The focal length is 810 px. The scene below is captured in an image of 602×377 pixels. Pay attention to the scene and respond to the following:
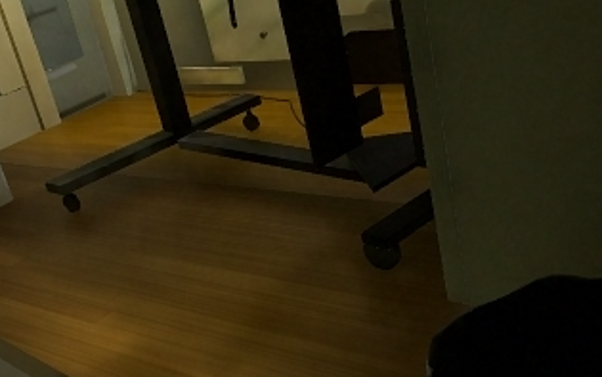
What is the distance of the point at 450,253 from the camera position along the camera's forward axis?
51.41 inches

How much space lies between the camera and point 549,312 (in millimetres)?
874

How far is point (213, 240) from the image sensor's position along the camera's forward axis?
2.020 meters

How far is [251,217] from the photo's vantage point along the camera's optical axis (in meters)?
2.103

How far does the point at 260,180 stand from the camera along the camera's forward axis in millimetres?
2330

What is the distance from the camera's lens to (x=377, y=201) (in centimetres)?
202.7

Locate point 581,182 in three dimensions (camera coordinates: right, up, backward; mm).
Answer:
(386, 7, -1117)

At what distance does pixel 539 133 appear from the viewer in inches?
44.21

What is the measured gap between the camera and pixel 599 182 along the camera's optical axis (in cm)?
110.2

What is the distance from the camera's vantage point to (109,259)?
204.3 cm

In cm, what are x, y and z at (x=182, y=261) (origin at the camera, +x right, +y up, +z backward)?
(-28.8, -17.7, -194.4)
